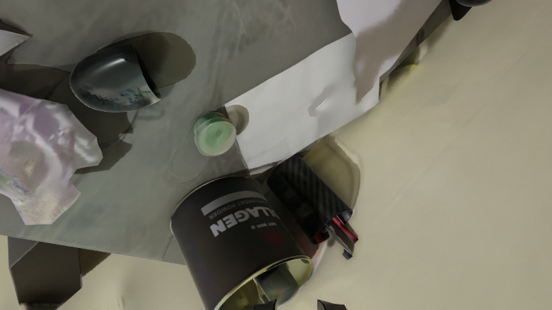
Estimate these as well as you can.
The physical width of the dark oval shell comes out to two inches.
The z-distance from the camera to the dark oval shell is eight inches.
